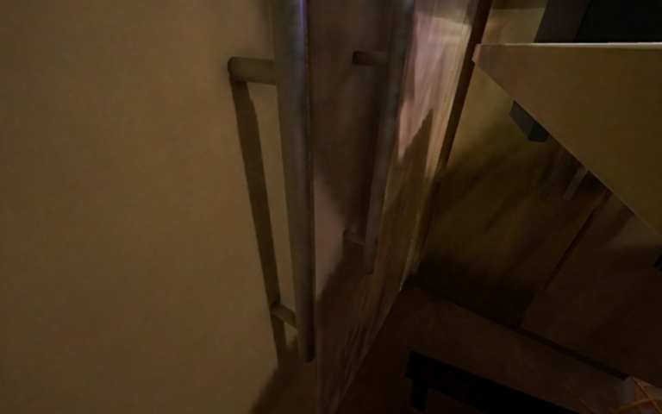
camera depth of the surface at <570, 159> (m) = 0.477
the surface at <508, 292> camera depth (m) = 0.659
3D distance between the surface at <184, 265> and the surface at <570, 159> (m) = 0.626
